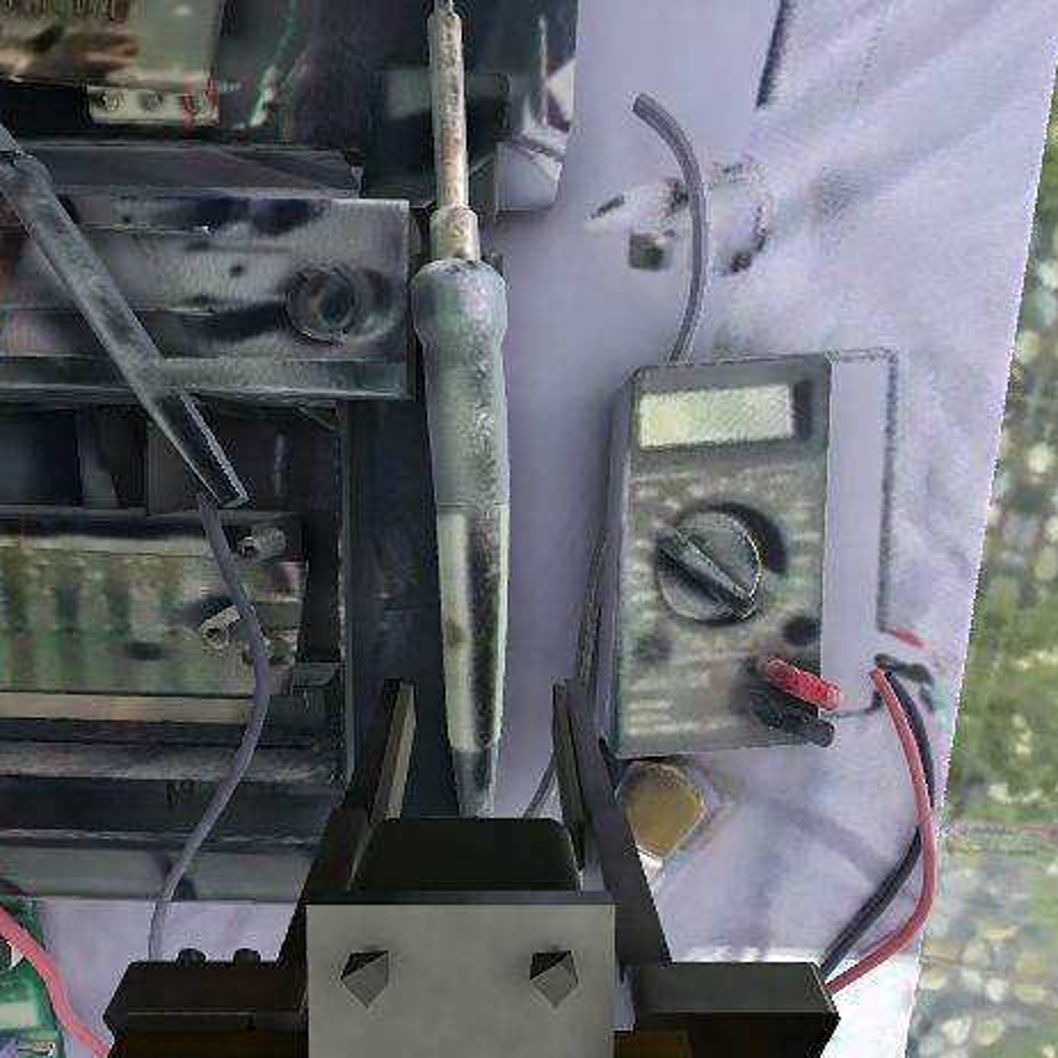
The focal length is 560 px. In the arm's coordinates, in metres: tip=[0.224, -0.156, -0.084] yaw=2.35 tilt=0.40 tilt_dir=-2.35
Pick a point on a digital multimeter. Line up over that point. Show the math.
Digital multimeter: at (675, 684)
Going straight down, the gripper lands at: (483, 690)
Gap right in the image ≈ 0.065 m
Gap up in the image ≈ -0.008 m
Image right, in the arm's axes = (cos(yaw), sin(yaw)) = (cos(2.35), sin(2.35)) = (-0.703, 0.711)
Image up, in the arm's axes = (-sin(yaw), cos(yaw)) = (-0.711, -0.703)
Move = gap right * image right + gap up * image up = 0.065 * (-0.703, 0.711) + (-0.008) * (-0.711, -0.703) = (-0.040, 0.052) m
Goal = tip + move = (0.224, -0.156) + (-0.040, 0.052) = (0.184, -0.104) m
Distance to move = sqrt((-0.040)^2 + 0.052^2) = 0.066 m
Already lined up (within 0.02 m)? 0.066 >= 0.02, so no
